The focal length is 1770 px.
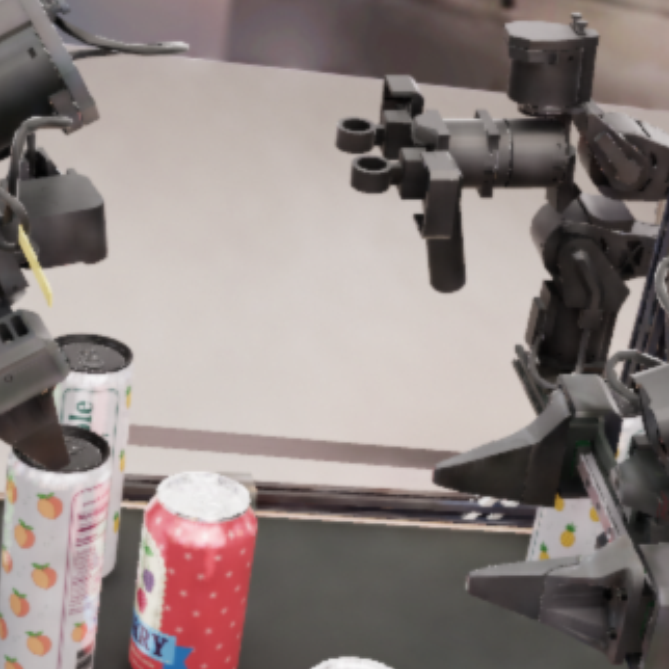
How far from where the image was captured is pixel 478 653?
112.9cm

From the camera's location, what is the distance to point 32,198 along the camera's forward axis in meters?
0.91

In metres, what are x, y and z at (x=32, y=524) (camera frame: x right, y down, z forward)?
(-0.165, 0.104, 0.964)

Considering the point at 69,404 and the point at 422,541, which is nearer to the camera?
the point at 69,404

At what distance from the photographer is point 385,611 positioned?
45.61 inches

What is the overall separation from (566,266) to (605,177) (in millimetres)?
78

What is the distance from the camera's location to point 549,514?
1.16m

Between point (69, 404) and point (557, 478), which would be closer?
point (557, 478)

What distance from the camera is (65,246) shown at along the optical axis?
899 millimetres

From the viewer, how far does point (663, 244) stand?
1.22 m

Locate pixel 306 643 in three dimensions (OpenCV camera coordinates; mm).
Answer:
(-18, 195, 1112)

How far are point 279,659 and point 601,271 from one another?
512mm

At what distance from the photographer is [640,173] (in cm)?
142.8

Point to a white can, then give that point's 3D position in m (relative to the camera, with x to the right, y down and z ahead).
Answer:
(46,532), at (-0.157, 0.108, 0.964)

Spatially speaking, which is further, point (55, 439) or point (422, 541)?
point (422, 541)

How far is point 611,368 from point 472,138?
555mm

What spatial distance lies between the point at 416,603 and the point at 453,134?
1.378ft

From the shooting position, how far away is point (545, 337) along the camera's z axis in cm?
150.4
